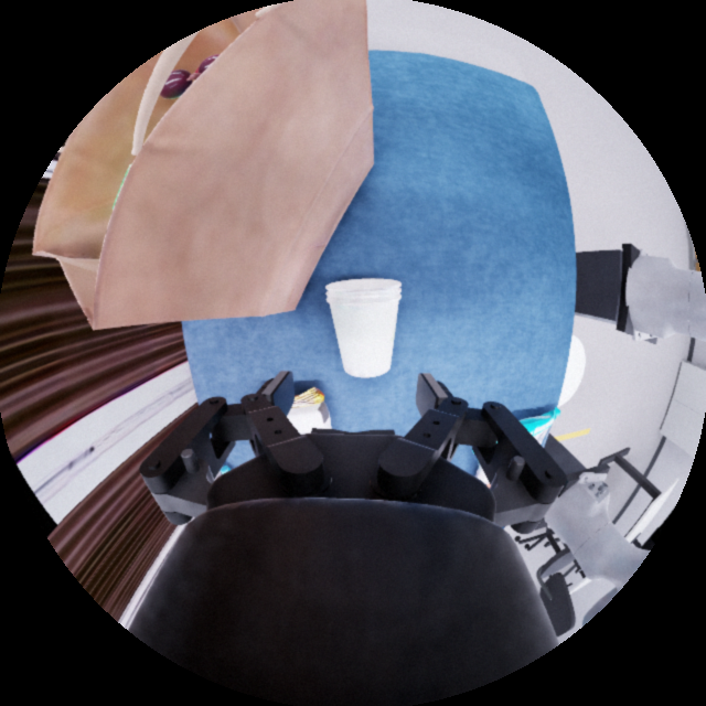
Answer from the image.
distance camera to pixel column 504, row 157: 22.0 cm
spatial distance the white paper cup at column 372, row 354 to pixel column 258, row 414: 16.7 cm
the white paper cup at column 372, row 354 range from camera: 24.0 cm
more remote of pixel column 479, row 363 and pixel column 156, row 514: Pixel column 156, row 514
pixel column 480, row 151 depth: 22.2 cm
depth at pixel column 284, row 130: 8.3 cm
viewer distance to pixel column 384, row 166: 23.9 cm
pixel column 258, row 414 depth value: 8.4 cm
